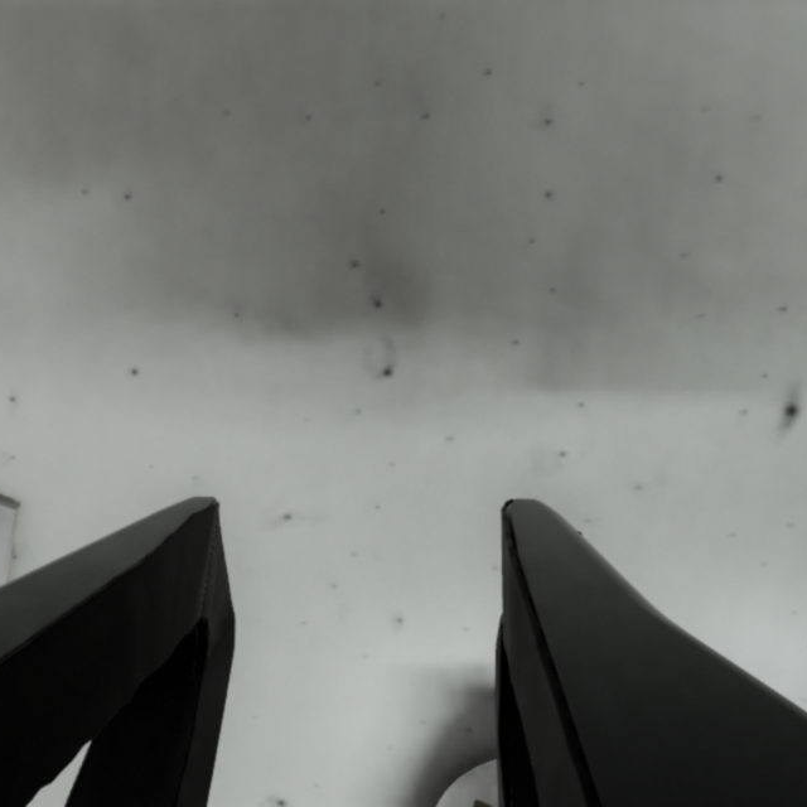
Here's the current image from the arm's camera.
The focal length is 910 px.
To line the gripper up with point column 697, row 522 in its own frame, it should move 1.6 inches to the right and 0.4 inches down.
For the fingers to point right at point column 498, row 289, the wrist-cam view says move up.
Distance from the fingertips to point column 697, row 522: 1.9 inches.
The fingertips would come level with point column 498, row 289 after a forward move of 1.3 inches.
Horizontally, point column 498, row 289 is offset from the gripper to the right.
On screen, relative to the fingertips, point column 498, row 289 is higher.
